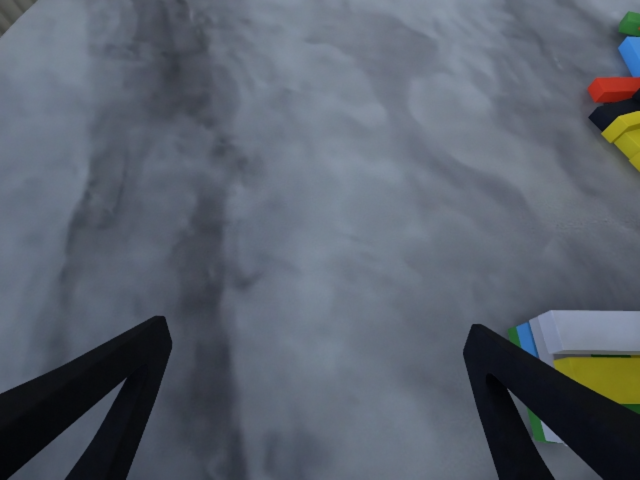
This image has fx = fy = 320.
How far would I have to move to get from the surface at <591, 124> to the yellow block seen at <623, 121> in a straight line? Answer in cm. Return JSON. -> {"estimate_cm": 2.2}
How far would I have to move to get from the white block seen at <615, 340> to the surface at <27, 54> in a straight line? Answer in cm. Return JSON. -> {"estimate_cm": 46.9}
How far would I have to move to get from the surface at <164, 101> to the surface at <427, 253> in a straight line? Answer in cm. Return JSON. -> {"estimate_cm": 23.6}
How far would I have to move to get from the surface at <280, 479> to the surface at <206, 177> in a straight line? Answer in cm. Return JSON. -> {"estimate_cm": 18.2}
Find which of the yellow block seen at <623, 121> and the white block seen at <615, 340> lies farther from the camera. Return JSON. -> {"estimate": "yellow block"}
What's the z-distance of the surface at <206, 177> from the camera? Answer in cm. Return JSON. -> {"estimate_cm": 22.5}
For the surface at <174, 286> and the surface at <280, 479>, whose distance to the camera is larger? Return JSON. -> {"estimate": "surface at <174, 286>"}
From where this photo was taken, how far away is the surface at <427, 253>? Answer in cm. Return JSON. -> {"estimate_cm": 19.4}
